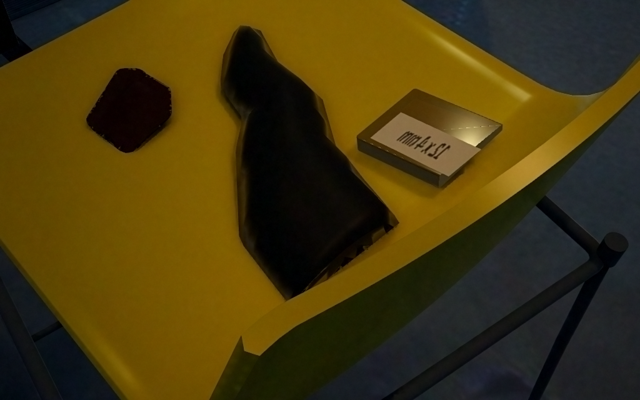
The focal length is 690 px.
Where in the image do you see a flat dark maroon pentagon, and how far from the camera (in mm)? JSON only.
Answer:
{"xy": [134, 110], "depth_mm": 585}

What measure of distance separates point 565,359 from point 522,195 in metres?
1.064

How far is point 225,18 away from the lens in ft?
2.176

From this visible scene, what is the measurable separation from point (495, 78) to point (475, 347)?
244 millimetres

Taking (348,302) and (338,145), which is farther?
(338,145)

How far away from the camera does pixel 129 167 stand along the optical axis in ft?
1.838

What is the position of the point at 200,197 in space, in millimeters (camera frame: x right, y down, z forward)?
(-95, -2, 544)

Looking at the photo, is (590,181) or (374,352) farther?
(590,181)

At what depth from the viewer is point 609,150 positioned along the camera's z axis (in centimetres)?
155.6

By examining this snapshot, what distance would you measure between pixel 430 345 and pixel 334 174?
2.611 ft

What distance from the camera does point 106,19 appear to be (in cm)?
64.0

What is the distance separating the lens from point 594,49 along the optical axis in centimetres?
177.9

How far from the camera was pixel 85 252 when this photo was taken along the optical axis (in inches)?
19.75

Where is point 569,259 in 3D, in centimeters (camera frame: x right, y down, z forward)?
(49.6, 11.9, 136.8)

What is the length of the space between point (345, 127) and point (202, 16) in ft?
0.632

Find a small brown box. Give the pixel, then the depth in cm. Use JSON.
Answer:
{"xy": [405, 140], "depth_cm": 55.1}

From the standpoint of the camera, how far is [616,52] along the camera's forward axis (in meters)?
1.774

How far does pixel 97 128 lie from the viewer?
1.910 ft

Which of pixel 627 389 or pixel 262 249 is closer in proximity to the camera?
pixel 262 249
